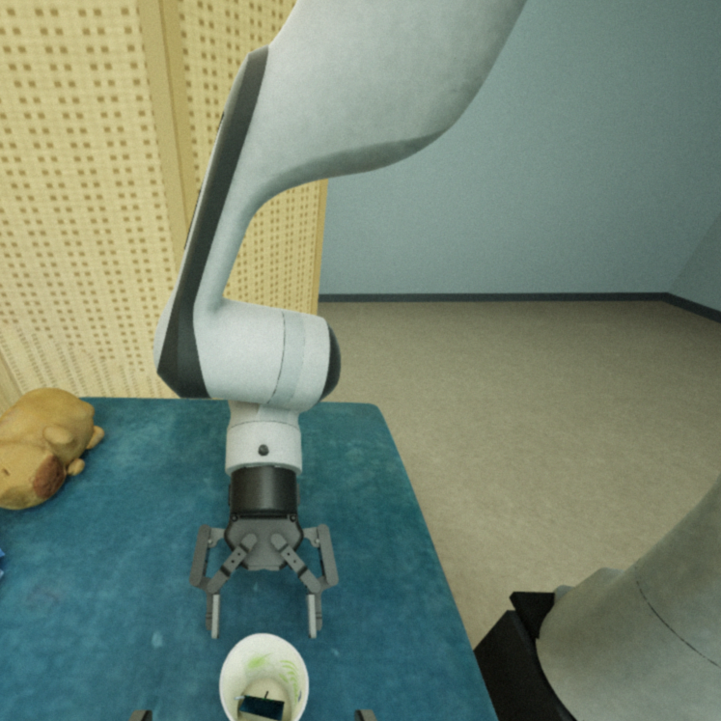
**Next: the brown capybara plush near (3, 476) or point (109, 200), which is closer to the camera? Reply in plain English.**
Between the brown capybara plush near (3, 476) and point (109, 200), the one closer to the camera is the brown capybara plush near (3, 476).

**Which object lies further away from the lens, point (247, 562) or point (53, 6)? Reply in plain English.**
Given point (247, 562) and point (53, 6), the farther one from the lens is point (53, 6).

**Tell me how far into the scene point (313, 359) sits, measured from the camera. In metres, please. Reply in plain English.**
The picture puts point (313, 359) at a depth of 0.329 m.

**Which is nearer in depth, point (72, 249) or point (167, 613)? Reply in plain English.**
Between point (167, 613) and point (72, 249), the nearer to the camera turns out to be point (167, 613).

**I'd like the distance from the camera to point (177, 538). In metres, please. Reply in plain English.**
Point (177, 538) is at a depth of 0.399 m.

